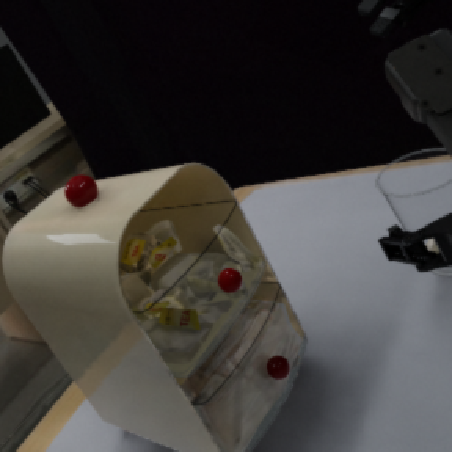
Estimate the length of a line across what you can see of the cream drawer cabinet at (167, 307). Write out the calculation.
Actual size ~ 22.7 cm
Edges: (73, 175), (261, 437)
Size in pixels = sqrt((261 - 73)**2 + (437 - 175)**2) = 322 px
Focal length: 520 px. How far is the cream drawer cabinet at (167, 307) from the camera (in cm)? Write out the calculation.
Depth = focal length * actual size / size in pixels = 520 * 22.7 / 322 = 36.7 cm
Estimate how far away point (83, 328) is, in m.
0.37
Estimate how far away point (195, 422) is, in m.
0.35
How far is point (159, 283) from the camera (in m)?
0.42
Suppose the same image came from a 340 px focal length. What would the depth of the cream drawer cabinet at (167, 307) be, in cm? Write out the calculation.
Depth = focal length * actual size / size in pixels = 340 * 22.7 / 322 = 24.0 cm
